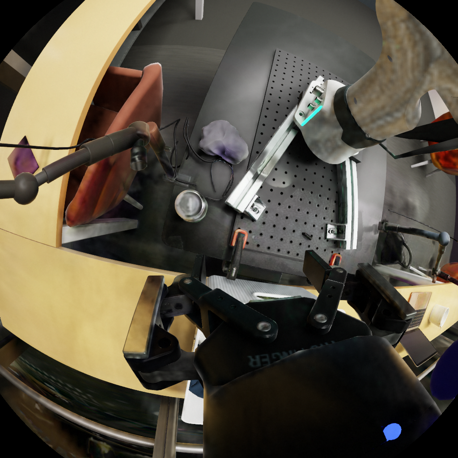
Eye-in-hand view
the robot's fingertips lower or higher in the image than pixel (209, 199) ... lower
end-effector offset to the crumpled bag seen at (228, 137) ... 1 cm to the left, 14 cm up and 26 cm forward
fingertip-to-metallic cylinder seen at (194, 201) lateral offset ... 7 cm to the left
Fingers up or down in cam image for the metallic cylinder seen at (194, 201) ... up
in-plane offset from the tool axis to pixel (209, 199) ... 5 cm to the left and 1 cm up
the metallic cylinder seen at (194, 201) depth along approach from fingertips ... 17 cm
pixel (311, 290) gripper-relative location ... 21 cm to the right, 23 cm down and 24 cm forward
